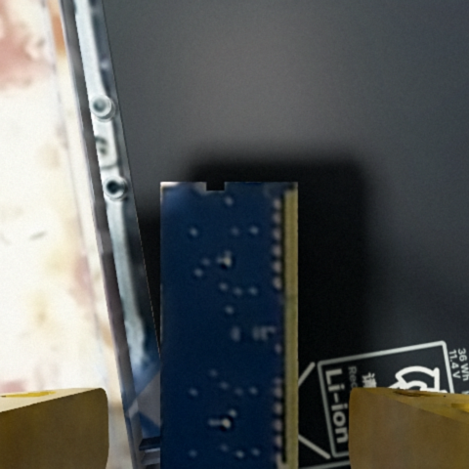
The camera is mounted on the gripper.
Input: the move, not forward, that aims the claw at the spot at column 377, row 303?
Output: In the wrist camera view, aligning the jaws with the spot at column 377, row 303 takes a move of 3.2 cm to the right and 1.8 cm up.
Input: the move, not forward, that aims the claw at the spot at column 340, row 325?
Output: In the wrist camera view, aligning the jaws with the spot at column 340, row 325 takes a move of 2.4 cm to the right and 1.3 cm up.
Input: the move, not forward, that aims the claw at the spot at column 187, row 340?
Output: In the wrist camera view, aligning the jaws with the spot at column 187, row 340 takes a move of 1.0 cm to the left and 1.0 cm up.
